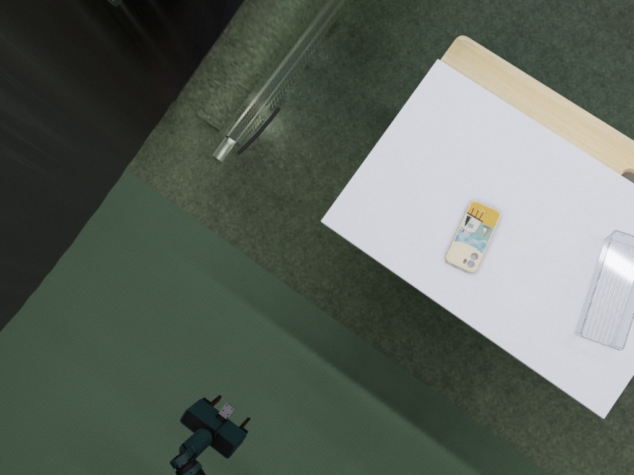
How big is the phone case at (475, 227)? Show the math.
Real size ≈ 16.5 cm
Edge pixels: (459, 267), (486, 205)
Size in the image = √((486 - 459)² + (267 - 205)²) = 68 px
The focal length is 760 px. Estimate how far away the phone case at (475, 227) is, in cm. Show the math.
Depth = focal length × real size / size in the image = 760 × 16.5 / 68 = 184.4 cm
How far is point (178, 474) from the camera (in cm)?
170.7
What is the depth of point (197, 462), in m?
1.73
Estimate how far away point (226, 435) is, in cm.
184.9
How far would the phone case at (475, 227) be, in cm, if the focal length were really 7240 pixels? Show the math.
Depth = focal length × real size / size in the image = 7240 × 16.5 / 68 = 1756.8 cm
